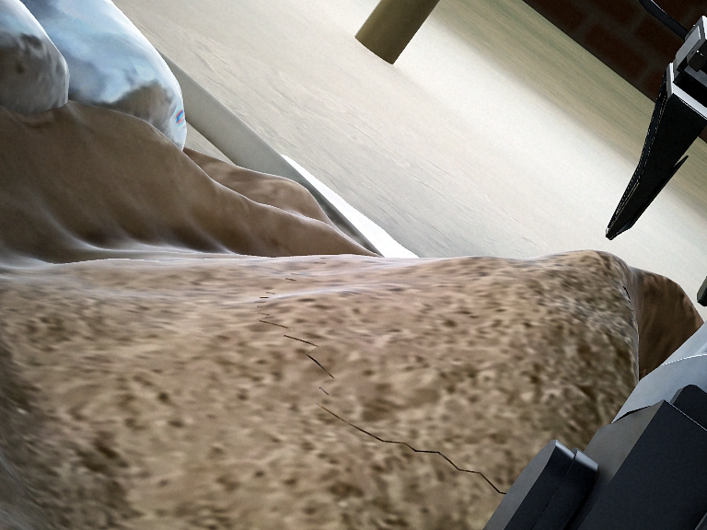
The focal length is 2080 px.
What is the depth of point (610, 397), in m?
0.997
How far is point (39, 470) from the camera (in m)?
0.887
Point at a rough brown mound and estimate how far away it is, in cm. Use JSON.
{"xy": [372, 380], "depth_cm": 98.0}
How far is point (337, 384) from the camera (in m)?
0.977
